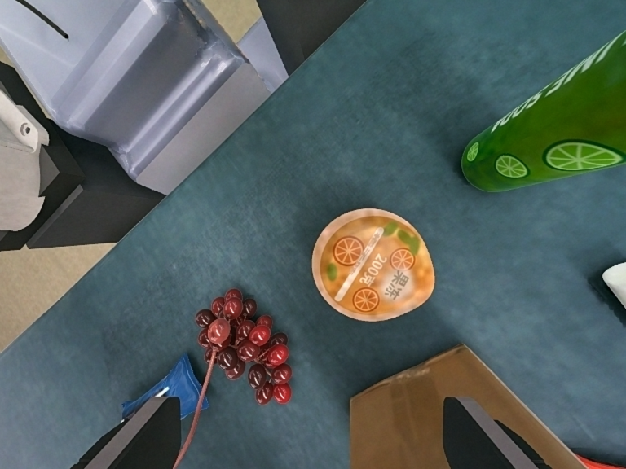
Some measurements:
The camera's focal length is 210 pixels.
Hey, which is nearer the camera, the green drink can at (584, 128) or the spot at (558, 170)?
The green drink can at (584, 128)
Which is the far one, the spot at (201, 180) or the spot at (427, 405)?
The spot at (201, 180)
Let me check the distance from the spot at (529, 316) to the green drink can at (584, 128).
About 17.5 cm
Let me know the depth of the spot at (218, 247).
About 24.5 cm
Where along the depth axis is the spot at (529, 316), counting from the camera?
About 18.9 cm
